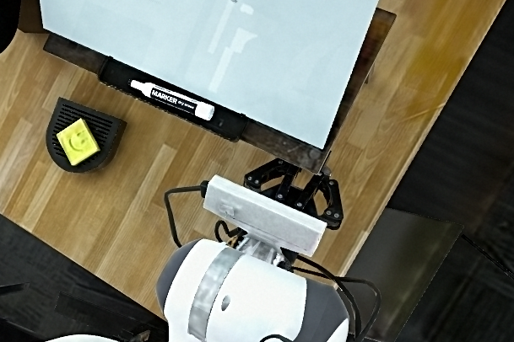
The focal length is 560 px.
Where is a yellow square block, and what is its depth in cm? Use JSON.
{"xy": [72, 136], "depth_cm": 90.2}
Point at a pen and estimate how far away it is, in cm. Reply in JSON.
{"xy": [165, 95], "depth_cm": 67.6}
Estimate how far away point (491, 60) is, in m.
1.445
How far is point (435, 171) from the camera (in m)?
1.468
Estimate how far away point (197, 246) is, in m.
0.542
